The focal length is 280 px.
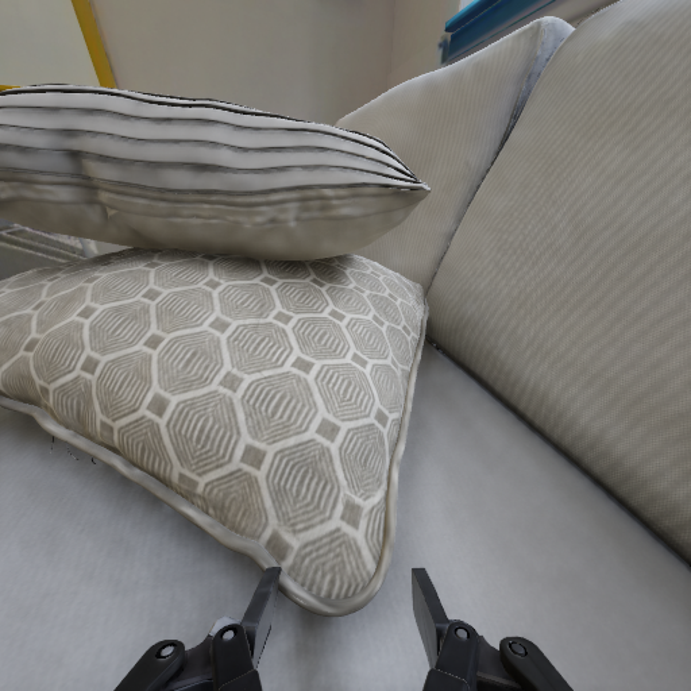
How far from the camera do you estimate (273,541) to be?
5.79 inches

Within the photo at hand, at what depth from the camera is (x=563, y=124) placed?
32.1 centimetres

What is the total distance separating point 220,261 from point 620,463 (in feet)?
1.299

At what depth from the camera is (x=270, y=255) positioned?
0.248 meters

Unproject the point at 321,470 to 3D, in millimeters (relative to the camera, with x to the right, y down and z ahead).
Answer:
(-14, 71, 157)

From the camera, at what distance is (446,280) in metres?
0.447

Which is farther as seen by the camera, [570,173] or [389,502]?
[570,173]

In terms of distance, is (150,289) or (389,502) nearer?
(389,502)

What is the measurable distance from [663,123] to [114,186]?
0.456 meters

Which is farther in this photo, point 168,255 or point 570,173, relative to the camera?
point 570,173

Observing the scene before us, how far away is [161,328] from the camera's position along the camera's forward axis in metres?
0.193

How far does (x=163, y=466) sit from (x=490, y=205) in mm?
474

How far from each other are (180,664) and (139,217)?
0.884 feet

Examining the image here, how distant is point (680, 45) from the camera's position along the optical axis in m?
0.243

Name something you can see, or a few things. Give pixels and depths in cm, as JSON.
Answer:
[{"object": "patterned beige pillow", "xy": [240, 366], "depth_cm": 17.7}, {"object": "small beige pillow", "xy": [211, 196], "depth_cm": 20.3}]

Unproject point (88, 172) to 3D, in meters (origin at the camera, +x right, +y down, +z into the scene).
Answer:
(-0.197, -0.133, 0.211)

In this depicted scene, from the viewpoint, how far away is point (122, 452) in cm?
17.3

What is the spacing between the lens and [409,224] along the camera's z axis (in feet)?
1.874
